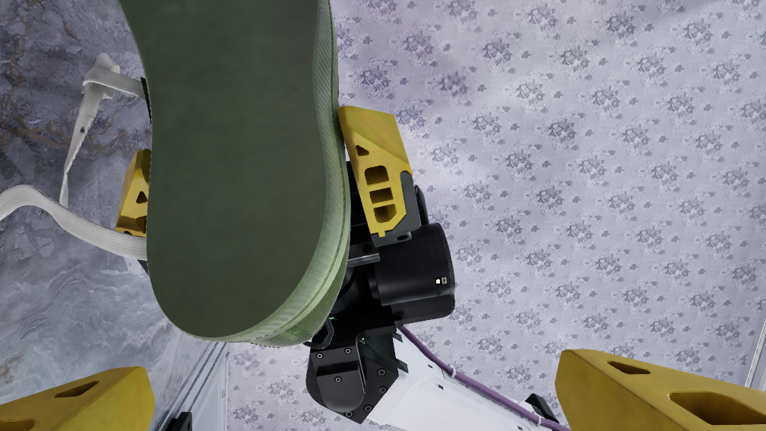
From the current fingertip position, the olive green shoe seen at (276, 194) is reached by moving 2.6 cm to the left, 2.5 cm up and 5.2 cm forward.
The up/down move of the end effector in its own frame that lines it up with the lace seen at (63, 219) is 0.3 cm up.
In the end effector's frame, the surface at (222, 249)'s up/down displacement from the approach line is 0.9 cm up.
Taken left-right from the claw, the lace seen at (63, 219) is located 12.5 cm to the left.
